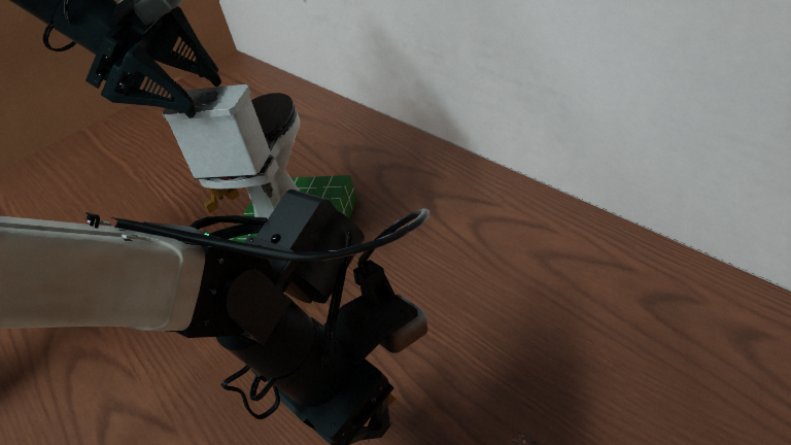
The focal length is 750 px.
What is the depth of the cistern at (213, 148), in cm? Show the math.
True size ≈ 8.9 cm
Edge pixels: (185, 157), (263, 133)
Size in the image = √((263 - 185)² + (157 - 133)²) = 82 px
Distance = focal length · true size / size in the image = 750 · 8.9 / 82 = 81.4 cm
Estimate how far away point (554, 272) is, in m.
0.853
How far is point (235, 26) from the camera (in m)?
1.505
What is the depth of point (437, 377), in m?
0.769
